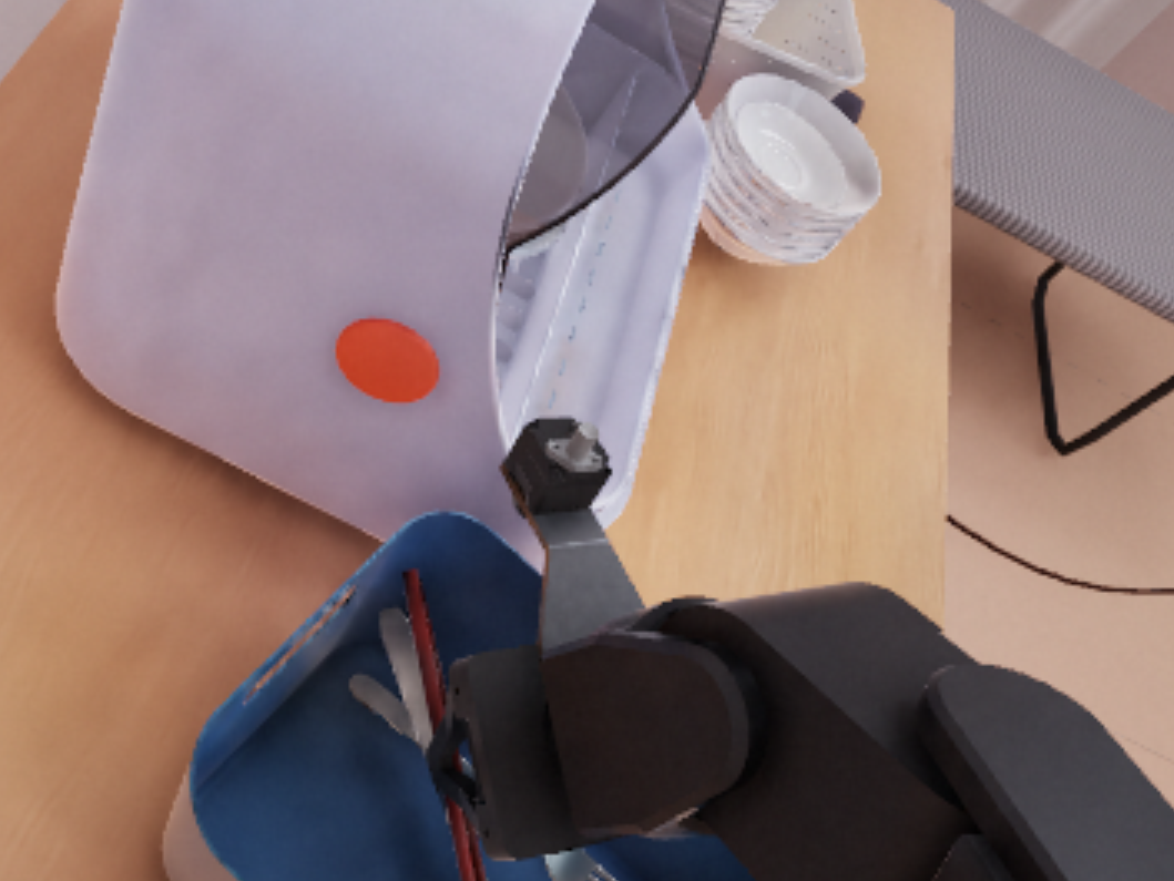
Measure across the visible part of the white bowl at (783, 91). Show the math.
Real span ~ 11.4 cm
Opposite edges: (728, 90), (872, 205)
Span in the image = sqrt((872 - 728)**2 + (205 - 90)**2) = 184 px
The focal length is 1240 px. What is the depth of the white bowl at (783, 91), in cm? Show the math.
Depth = focal length * real span / span in the image = 1240 * 11.4 / 184 = 76.8 cm
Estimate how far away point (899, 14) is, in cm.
107.7
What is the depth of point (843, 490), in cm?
74.9
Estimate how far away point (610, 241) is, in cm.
71.9
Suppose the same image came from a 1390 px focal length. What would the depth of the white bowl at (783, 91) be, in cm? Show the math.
Depth = focal length * real span / span in the image = 1390 * 11.4 / 184 = 86.1 cm
